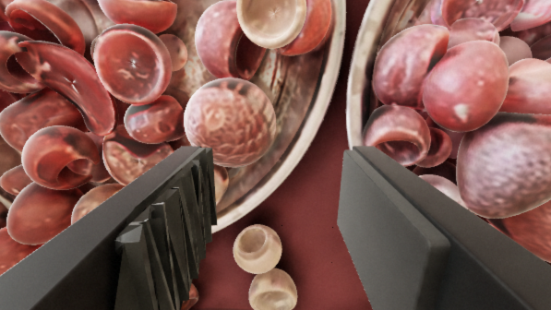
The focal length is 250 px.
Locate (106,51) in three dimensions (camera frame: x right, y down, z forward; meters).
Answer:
(-0.089, -0.054, 0.128)

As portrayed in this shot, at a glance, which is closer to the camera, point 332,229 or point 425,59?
point 425,59

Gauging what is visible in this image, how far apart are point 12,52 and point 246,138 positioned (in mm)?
133

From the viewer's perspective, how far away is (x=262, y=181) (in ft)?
0.475

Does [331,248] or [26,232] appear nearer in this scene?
[26,232]

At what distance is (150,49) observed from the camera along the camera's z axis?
0.128 metres

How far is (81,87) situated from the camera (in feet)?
0.448

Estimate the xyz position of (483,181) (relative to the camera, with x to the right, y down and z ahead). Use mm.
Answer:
(83, 11, 101)

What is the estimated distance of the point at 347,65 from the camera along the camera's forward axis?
158 millimetres

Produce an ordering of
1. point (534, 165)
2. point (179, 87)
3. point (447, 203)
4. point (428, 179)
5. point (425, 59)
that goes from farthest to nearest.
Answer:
point (179, 87), point (428, 179), point (425, 59), point (534, 165), point (447, 203)

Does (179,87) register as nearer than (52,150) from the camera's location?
No

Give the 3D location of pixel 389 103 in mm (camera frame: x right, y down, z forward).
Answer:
(60, -27, 132)

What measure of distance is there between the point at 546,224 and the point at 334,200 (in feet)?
0.321

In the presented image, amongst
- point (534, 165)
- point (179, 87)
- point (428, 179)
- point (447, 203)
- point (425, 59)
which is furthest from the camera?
point (179, 87)

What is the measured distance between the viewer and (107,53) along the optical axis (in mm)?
129

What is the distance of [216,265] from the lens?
17.7 centimetres

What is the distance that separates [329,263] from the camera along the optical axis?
17.4cm

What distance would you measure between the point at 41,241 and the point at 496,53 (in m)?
0.236

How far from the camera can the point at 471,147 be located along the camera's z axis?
0.109 meters

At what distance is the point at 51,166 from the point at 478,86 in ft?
0.647

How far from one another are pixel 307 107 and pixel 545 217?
11.8 cm

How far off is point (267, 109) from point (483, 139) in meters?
0.095

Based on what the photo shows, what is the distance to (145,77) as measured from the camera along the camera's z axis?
13.5 centimetres
